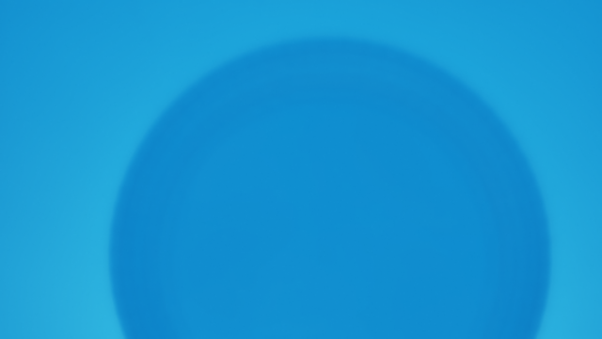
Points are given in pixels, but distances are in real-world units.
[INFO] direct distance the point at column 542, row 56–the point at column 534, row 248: 0.059 meters
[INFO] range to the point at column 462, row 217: 0.230 meters
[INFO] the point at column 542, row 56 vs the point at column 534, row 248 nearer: the point at column 542, row 56
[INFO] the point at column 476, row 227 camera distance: 0.229 meters
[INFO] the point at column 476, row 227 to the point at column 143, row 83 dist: 0.091 meters
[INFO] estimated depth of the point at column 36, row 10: 0.140 meters
